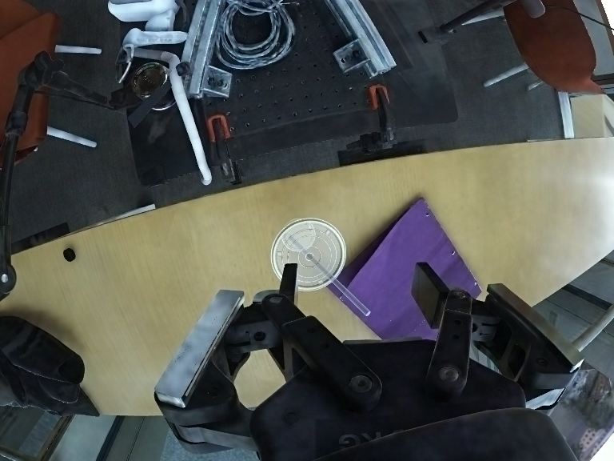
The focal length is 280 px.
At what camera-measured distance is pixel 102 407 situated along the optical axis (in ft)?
1.637

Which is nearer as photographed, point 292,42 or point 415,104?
point 292,42

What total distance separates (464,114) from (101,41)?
1852 millimetres

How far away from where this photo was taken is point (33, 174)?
967 millimetres

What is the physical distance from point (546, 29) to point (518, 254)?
36.91 inches

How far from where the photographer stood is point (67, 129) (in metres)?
0.964

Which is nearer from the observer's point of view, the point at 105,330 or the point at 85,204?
the point at 105,330

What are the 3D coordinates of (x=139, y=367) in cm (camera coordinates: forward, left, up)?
(48.9, 36.0, -29.5)

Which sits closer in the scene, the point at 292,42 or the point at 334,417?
the point at 334,417

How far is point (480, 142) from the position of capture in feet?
4.183

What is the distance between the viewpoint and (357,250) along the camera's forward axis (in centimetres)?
50.0

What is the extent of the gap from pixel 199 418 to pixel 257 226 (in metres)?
0.411

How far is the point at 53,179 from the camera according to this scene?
998mm

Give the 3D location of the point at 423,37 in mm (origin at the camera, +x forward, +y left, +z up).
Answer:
(423, -221, 368)

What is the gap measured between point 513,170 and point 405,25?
393 mm

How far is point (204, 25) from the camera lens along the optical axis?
33.7 cm

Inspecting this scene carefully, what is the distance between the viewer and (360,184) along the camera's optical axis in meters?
0.476

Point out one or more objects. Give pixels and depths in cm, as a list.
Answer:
- aluminium bars [347, 10]: 36.0 cm
- chair [548, 36]: 63.7 cm
- grey cable coil [275, 23]: 37.1 cm
- white tube [178, 71]: 32.8 cm
- metal bracket [357, 59]: 41.0 cm
